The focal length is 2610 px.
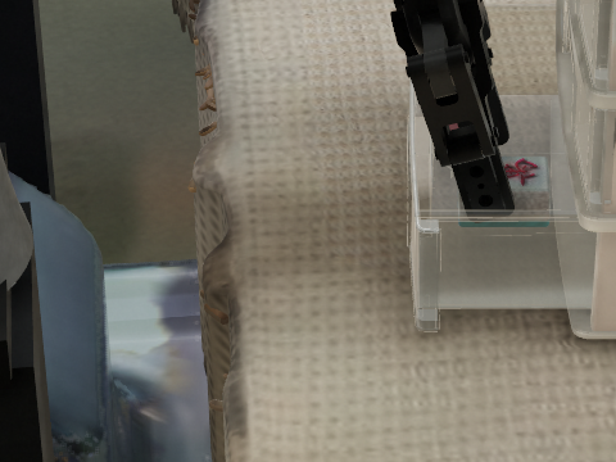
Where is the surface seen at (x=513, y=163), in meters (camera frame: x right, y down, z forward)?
(0.097, -0.032, 1.226)

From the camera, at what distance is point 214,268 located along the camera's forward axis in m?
1.223

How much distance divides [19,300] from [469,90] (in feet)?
0.779

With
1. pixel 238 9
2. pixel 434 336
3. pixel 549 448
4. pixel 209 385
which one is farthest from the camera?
pixel 238 9

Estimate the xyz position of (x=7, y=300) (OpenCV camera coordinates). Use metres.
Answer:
(-0.134, 0.031, 1.160)

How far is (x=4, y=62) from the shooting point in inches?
64.50

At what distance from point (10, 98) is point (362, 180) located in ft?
1.425

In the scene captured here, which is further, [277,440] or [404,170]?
[404,170]

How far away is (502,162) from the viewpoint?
3.853 feet

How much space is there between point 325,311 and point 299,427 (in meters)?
0.088

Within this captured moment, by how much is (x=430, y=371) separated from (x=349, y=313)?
5.8cm

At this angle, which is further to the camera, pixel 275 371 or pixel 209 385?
pixel 209 385

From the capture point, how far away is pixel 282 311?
1185 millimetres

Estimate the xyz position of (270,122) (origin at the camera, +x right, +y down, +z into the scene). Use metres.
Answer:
(-0.019, -0.055, 1.330)

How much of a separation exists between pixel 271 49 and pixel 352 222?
180 millimetres

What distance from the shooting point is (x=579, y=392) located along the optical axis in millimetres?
1127

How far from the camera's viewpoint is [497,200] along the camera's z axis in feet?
3.847

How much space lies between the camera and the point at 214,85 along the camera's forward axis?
1.372 m

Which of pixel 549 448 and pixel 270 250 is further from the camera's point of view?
pixel 270 250

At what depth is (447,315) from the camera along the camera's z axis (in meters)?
1.179

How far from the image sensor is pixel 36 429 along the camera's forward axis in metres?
1.176

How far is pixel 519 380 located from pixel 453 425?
43 millimetres

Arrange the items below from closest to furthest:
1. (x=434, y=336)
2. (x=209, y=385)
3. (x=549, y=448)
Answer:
(x=549, y=448) < (x=434, y=336) < (x=209, y=385)
